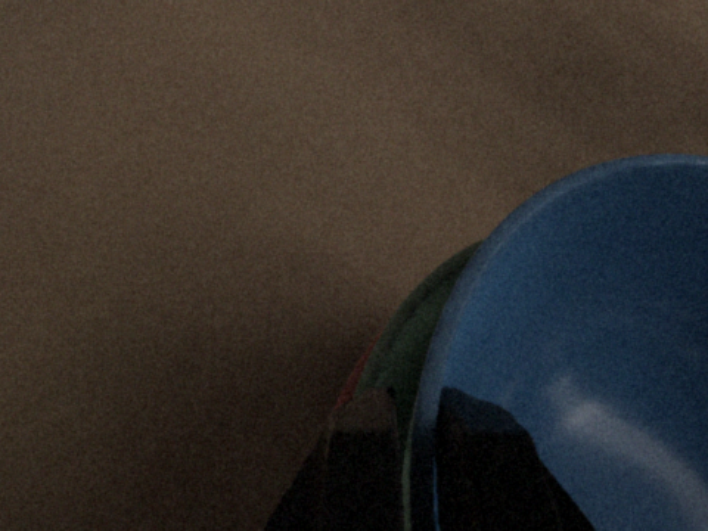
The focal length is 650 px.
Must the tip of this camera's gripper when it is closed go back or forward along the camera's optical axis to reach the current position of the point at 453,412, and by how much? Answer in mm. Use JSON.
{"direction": "back", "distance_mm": 18}

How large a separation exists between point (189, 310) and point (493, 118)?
0.487ft

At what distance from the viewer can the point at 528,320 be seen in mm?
138

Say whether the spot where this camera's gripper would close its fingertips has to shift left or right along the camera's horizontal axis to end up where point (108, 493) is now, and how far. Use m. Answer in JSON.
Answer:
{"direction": "left", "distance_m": 0.074}

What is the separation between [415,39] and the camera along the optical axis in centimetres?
27.8

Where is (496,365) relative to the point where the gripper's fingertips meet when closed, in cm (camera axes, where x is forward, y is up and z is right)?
(3.3, -0.2, 1.9)

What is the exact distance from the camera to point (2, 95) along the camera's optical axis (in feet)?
0.712

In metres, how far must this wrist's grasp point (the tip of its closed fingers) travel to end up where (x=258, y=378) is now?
0.101

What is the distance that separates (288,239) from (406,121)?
0.244 ft

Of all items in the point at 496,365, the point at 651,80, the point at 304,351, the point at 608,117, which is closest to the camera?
the point at 496,365

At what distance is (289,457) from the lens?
186 millimetres

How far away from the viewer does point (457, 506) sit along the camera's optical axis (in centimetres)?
7.2

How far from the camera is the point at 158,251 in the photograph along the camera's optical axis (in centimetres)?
20.5

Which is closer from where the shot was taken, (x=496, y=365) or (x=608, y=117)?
(x=496, y=365)

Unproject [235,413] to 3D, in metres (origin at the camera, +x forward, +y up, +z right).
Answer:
(0.188, -0.042, -0.034)

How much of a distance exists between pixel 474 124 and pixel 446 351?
19.1 cm

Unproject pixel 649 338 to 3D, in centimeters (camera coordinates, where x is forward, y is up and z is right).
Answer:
(15.1, -1.7, 7.0)

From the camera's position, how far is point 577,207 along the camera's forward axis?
0.386ft

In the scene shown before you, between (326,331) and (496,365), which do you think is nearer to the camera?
(496,365)

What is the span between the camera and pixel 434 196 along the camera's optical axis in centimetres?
24.2

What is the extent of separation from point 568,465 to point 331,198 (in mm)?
125

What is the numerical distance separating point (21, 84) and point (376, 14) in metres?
0.142

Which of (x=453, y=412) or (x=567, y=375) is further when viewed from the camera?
(x=567, y=375)

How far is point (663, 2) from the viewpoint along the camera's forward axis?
0.341 metres

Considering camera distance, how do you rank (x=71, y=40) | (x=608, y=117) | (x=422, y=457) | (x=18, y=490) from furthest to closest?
(x=608, y=117), (x=71, y=40), (x=18, y=490), (x=422, y=457)

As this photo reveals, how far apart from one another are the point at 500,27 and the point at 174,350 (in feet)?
0.684

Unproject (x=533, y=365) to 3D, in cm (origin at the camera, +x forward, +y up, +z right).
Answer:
(14.2, -2.2, 4.0)
